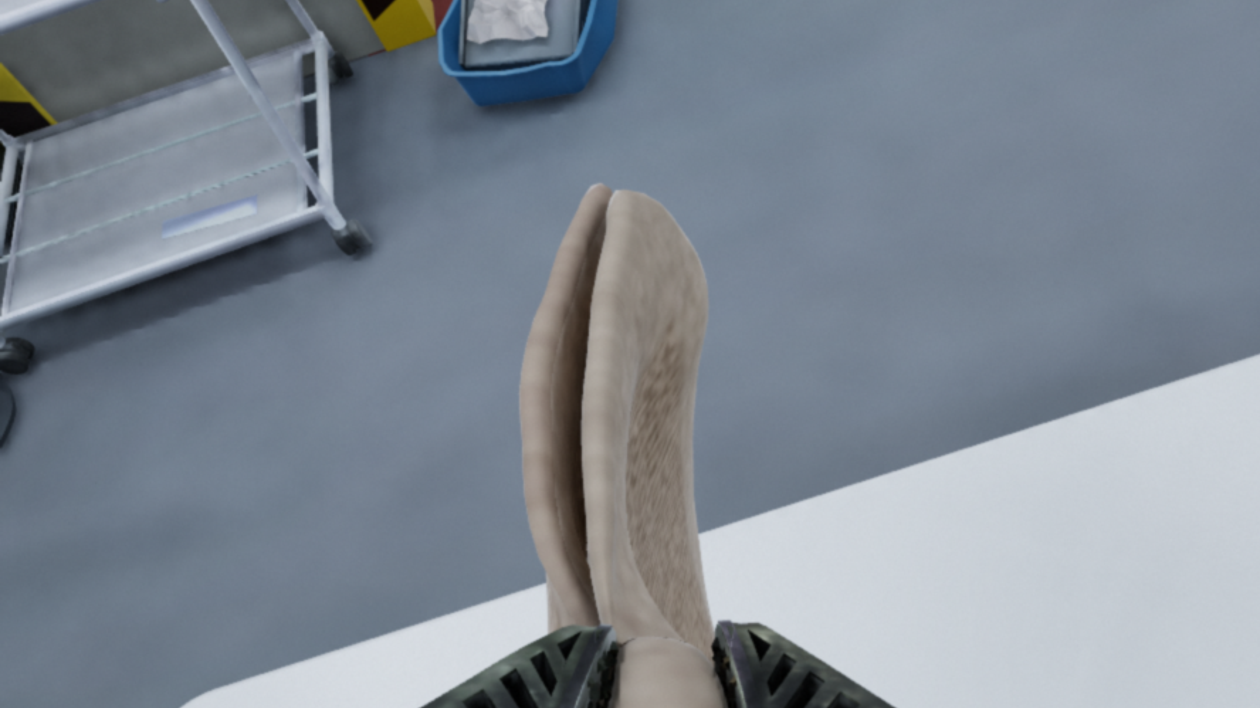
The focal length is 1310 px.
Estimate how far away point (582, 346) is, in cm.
16.2
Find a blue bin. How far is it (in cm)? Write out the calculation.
Location: (520, 4)
Edge pixels: (446, 13), (616, 11)
Apparent span = sqrt((616 - 446)^2 + (13 - 11)^2) = 170 px
Physical span: about 25.5 cm
Distance from the camera = focal length * physical span / apparent span = 1310 * 25.5 / 170 = 196.5 cm
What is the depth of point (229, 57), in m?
1.630
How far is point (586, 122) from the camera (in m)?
1.917
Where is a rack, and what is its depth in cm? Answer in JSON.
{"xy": [250, 156], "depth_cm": 192.8}
